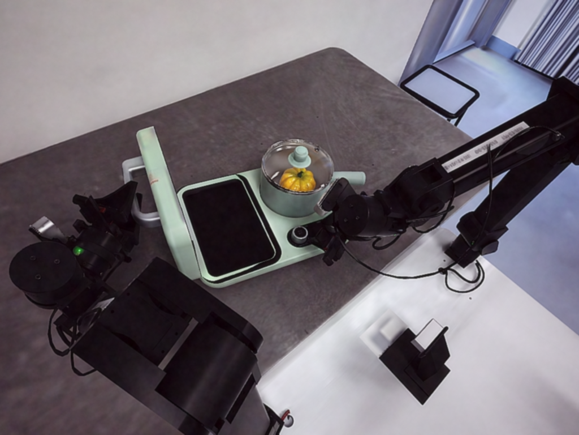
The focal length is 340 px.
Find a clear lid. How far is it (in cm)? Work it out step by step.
Location: (299, 168)
Opposite edges: (263, 166), (333, 166)
Span in the image = 333 − 263 = 70 px
Physical span ≈ 15.5 cm
Depth = focal length × physical span ÷ span in the image = 340 × 15.5 ÷ 70 = 75.3 cm
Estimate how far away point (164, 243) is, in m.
0.758
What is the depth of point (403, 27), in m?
1.607
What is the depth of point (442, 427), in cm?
60.5
